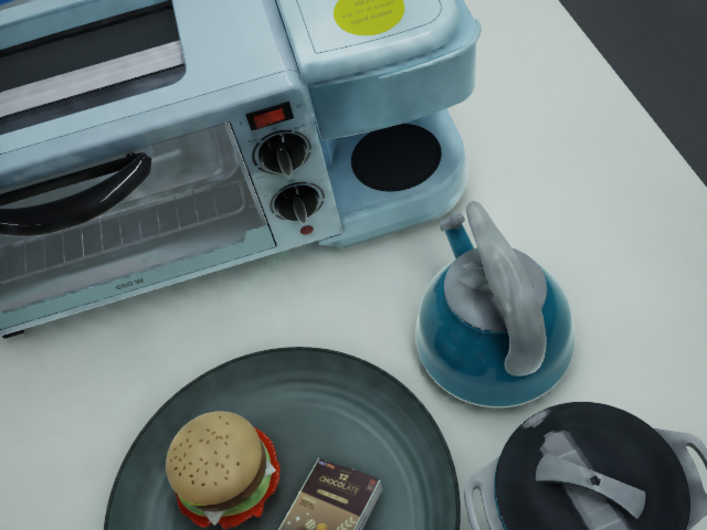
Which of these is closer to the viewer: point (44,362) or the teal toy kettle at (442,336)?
The teal toy kettle at (442,336)

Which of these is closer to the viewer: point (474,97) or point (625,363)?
Point (625,363)

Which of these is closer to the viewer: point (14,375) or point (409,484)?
Point (409,484)

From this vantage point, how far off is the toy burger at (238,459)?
Around 53.8 cm

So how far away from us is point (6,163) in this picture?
Around 54.1 cm

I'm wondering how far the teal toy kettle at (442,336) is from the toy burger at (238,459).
Around 16.9 cm

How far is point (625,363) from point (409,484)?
Around 19.1 cm

